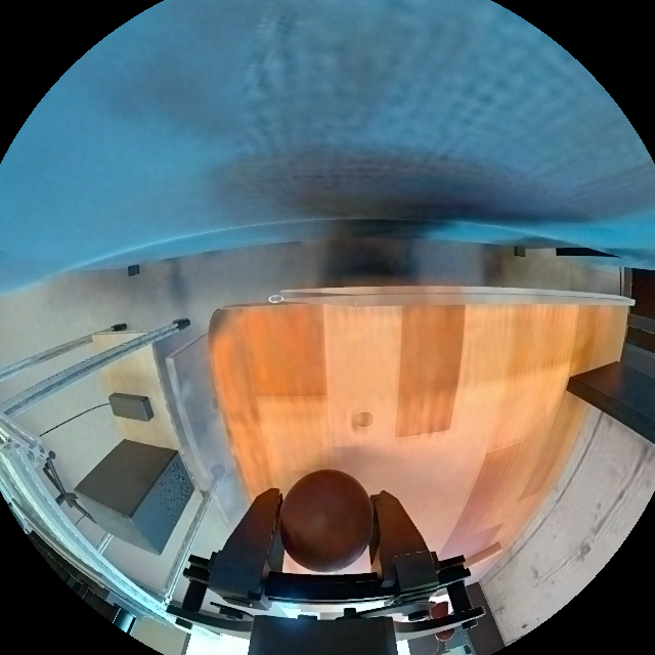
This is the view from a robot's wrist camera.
the dark brown egg located at 332,513 depth value (centimeters): 6.7
point 478,413 depth value (centimeters): 10.6
point 173,440 depth value (centimeters): 53.1
point 381,320 depth value (centimeters): 9.6
